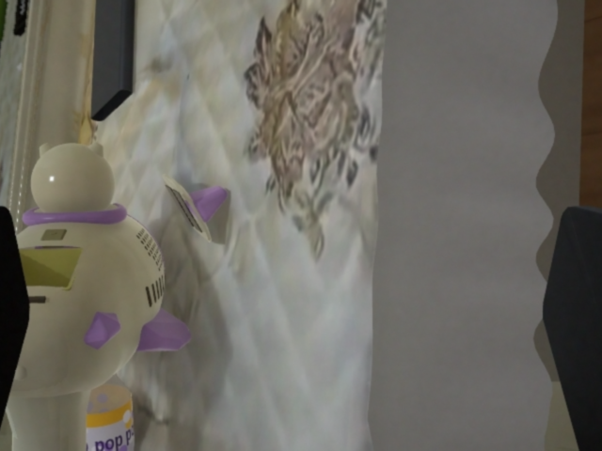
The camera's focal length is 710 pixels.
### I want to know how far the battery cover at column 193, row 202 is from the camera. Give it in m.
Close to 0.343 m.

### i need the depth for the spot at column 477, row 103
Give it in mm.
311 mm or so.

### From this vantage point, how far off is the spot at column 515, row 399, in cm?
Somewhere near 31.1 cm.

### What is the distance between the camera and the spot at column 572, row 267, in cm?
About 7.4 cm.

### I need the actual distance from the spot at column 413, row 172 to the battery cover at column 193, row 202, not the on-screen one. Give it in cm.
11.2 cm

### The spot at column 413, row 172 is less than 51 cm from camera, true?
yes

